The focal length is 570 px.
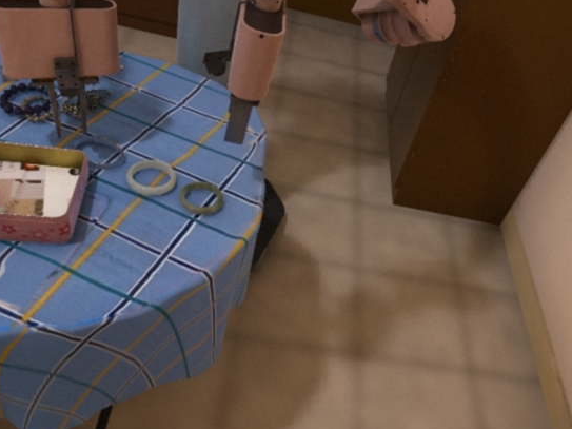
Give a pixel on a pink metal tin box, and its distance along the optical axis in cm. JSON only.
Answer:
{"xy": [21, 154], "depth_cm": 87.8}

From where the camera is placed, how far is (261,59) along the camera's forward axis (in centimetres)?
67.7

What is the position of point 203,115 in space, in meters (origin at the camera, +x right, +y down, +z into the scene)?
(-0.146, -0.180, 1.057)

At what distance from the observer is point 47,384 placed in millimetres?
802

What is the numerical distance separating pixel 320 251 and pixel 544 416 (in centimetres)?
74.7

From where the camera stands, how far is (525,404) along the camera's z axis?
1.438 m

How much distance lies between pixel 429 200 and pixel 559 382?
69.8cm

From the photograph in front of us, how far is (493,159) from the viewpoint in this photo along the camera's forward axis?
172.3 centimetres

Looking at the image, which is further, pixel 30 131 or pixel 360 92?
pixel 360 92

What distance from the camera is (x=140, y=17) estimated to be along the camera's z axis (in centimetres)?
233.2

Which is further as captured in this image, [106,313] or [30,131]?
[30,131]

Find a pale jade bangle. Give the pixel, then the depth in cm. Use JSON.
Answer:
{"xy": [160, 166], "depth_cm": 93.1}

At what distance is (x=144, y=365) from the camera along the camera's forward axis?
0.891m

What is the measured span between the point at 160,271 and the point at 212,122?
349 mm

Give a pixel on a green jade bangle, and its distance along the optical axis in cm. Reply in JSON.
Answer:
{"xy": [218, 203], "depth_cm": 88.8}

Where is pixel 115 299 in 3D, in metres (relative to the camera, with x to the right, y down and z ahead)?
(-0.214, 0.108, 0.754)

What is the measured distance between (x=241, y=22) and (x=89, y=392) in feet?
1.869

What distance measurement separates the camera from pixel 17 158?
0.884m

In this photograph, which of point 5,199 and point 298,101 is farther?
point 298,101

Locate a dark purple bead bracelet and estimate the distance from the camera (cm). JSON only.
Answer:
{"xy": [23, 86], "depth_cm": 100.1}

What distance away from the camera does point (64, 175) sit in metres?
0.888
